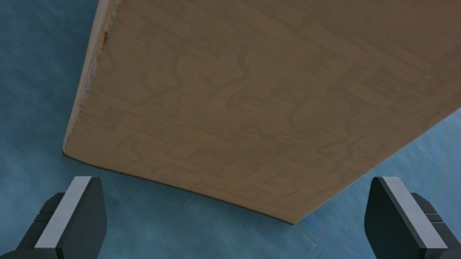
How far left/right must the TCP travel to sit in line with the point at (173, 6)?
left: 1.9 cm
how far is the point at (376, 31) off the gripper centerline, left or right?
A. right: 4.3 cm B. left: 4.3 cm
A
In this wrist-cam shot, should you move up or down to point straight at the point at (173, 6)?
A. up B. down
A
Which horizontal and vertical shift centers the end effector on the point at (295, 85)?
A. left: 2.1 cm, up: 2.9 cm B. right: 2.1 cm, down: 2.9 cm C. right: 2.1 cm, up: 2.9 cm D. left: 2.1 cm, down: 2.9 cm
C
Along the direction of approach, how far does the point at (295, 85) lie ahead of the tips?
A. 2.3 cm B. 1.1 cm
A
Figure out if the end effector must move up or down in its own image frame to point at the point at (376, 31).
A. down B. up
B
